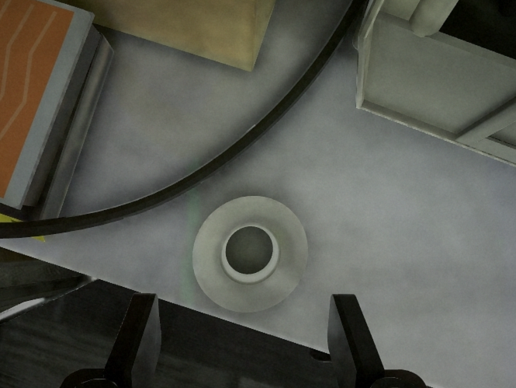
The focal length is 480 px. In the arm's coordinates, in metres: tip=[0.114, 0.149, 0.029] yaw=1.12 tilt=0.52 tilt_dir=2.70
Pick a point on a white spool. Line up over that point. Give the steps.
White spool: pixel (254, 295)
Spot straight below the gripper: (245, 299)
Error right in the picture ≈ 0.004 m
Error up in the picture ≈ 0.002 m
Picture right, in the arm's axes = (cos(yaw), sin(yaw)) = (cos(1.12), sin(1.12)) = (0.436, 0.900)
Picture up, in the arm's axes = (-sin(yaw), cos(yaw)) = (-0.900, 0.436)
Move = error right * picture right + error up * picture up = 0.004 * (0.436, 0.900) + 0.002 * (-0.900, 0.436) = (0.000, 0.004) m
Target = tip + move = (0.114, 0.149) + (0.000, 0.004) = (0.114, 0.153) m
Distance to move = sqrt(0.000^2 + 0.004^2) = 0.004 m
Already lined up (within 0.02 m)? 0.004 < 0.02, so yes
